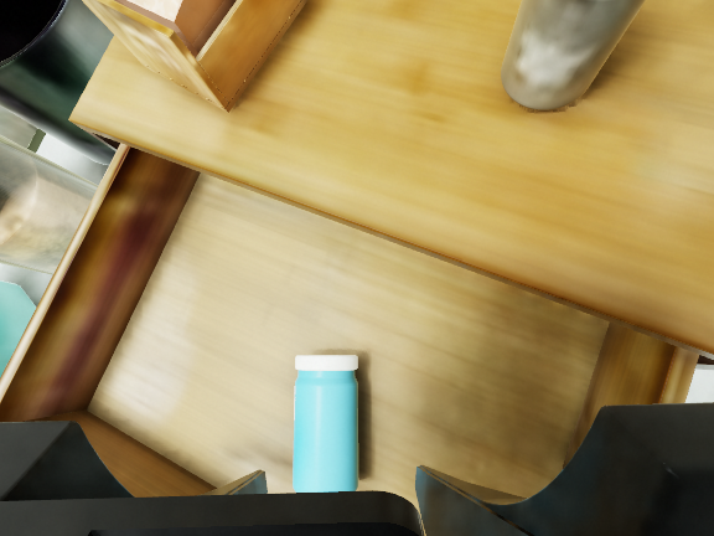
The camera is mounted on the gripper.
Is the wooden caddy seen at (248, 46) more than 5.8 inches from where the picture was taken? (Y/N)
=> Y
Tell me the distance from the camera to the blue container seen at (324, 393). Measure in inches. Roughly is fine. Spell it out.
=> ten inches
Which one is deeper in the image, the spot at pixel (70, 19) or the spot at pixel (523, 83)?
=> the spot at pixel (70, 19)
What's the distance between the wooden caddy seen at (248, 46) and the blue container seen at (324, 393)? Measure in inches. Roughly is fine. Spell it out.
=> eight inches
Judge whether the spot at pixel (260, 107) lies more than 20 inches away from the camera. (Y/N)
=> N
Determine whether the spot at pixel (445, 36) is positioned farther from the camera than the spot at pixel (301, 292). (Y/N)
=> N
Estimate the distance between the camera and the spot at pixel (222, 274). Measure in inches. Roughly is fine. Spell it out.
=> twelve inches
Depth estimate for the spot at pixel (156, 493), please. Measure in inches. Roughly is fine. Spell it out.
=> ten inches
